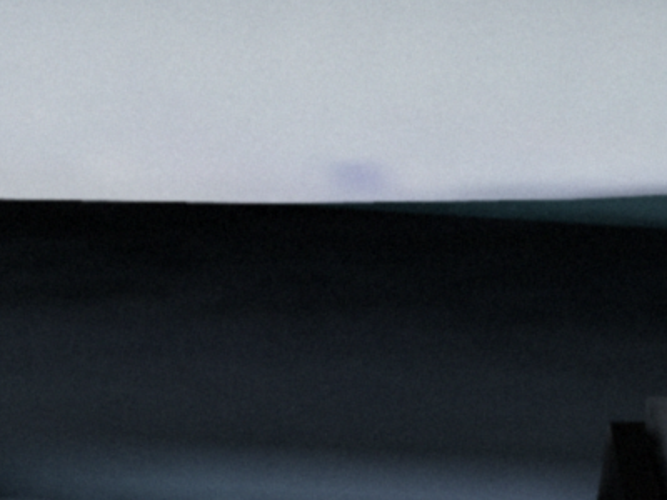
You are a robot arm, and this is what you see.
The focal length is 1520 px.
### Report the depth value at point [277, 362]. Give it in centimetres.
approx. 18.7 cm

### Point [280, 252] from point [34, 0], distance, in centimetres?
approx. 5.2 cm

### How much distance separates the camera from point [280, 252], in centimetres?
approx. 20.5 cm

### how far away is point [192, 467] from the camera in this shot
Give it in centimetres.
approx. 17.2 cm

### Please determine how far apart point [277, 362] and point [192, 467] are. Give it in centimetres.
approx. 2.1 cm

